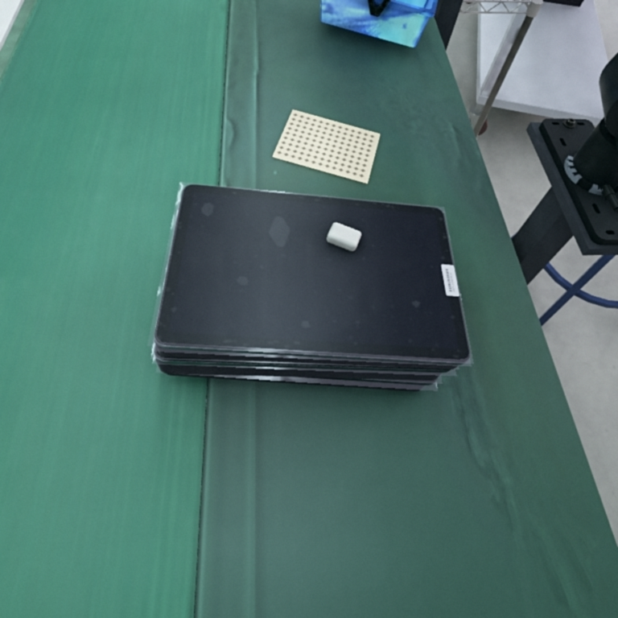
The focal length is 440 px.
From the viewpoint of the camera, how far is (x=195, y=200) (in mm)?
383

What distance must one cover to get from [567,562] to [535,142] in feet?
1.601

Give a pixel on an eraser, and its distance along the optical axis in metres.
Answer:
[352, 235], 0.373 metres

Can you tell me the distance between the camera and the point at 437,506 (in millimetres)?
368

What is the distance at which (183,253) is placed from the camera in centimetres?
35.5

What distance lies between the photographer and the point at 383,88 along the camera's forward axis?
0.639 meters

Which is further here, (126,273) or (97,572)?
(126,273)

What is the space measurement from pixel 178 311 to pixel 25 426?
175mm

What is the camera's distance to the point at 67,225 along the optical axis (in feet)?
1.557

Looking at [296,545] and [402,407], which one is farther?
[402,407]

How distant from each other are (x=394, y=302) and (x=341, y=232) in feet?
0.244

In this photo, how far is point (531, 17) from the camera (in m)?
1.117

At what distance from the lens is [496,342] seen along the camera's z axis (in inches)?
17.88

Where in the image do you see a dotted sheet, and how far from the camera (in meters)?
(337, 151), 0.560 meters

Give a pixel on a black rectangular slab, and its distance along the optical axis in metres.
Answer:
[215,290], 0.342 metres

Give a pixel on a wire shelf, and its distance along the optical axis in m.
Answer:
[516, 44], 1.181 m

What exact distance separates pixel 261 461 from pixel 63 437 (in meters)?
0.166

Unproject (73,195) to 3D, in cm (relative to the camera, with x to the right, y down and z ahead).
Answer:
(-26.2, -12.7, 49.5)

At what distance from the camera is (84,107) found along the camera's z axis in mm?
566

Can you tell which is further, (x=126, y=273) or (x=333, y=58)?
(x=333, y=58)

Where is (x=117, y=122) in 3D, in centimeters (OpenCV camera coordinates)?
(-24.0, -23.3, 55.7)

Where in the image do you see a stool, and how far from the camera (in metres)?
[581,283], 1.150 metres
